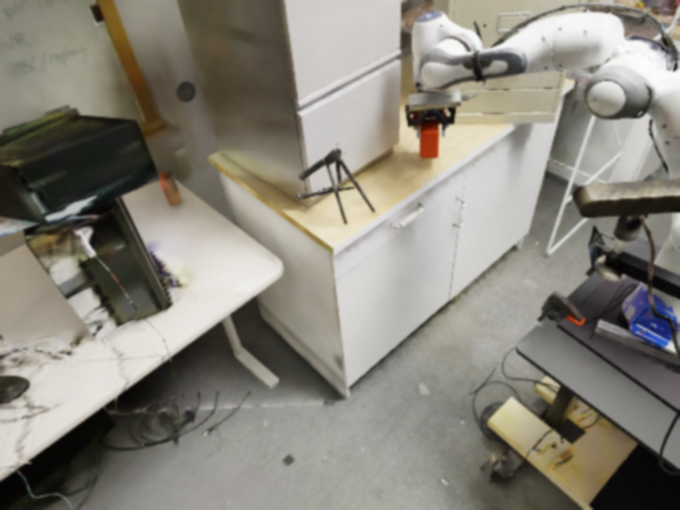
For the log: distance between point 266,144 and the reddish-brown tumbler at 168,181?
0.49 metres
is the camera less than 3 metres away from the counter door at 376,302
Yes
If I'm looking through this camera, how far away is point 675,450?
1.07 metres
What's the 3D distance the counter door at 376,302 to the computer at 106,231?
0.89 metres
